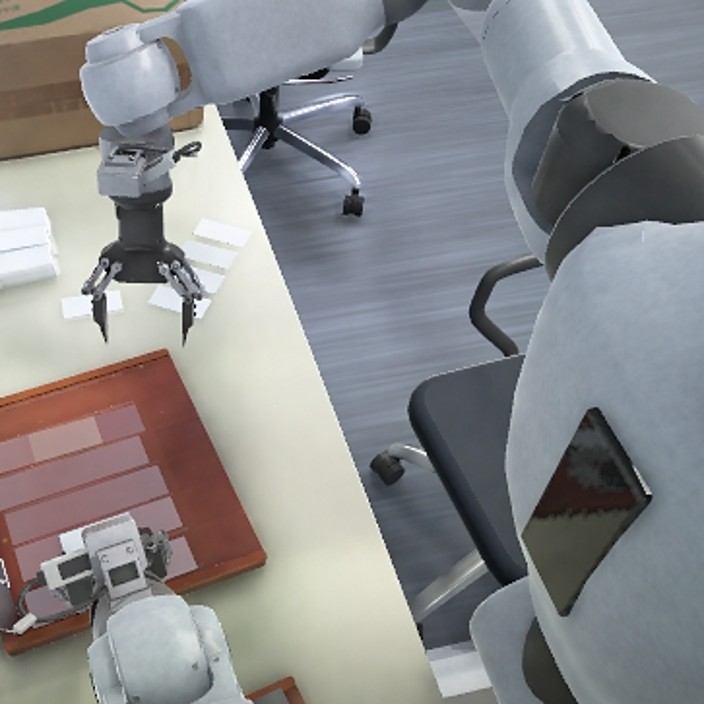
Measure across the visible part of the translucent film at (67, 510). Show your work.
True size ~ 17.0 cm
Edge pixels: (9, 529), (162, 479)
Size in the image = sqrt((162 - 9)**2 + (529 - 479)**2) = 161 px
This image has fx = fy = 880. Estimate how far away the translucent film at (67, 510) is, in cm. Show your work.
Depth = focal length * true size / size in the image = 880 * 17.0 / 161 = 92.9 cm
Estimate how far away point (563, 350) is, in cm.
49.9
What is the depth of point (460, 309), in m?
2.161
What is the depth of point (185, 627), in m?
0.602
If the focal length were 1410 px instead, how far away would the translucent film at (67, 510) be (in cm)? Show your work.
Depth = focal length * true size / size in the image = 1410 * 17.0 / 161 = 148.9 cm
